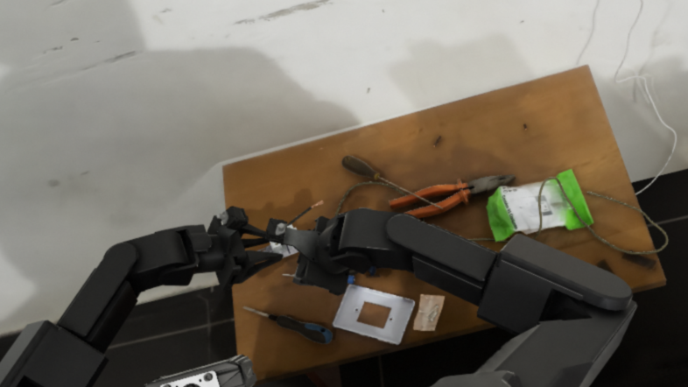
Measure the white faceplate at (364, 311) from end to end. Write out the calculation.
Real size: about 12.0 cm
Endpoints: (339, 304), (407, 323)
Size in the image = sqrt((407 - 339)^2 + (323 - 304)^2) = 71 px
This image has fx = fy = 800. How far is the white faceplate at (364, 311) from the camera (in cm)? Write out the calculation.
Distance from the camera = focal length * real size / size in the image = 800 * 12.0 / 71 = 135.2 cm
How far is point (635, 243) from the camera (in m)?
1.260
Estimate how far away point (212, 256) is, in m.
1.206
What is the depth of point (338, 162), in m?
1.448
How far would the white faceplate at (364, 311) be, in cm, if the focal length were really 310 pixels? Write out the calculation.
Distance from the camera = focal length * real size / size in the image = 310 * 12.0 / 71 = 52.4 cm
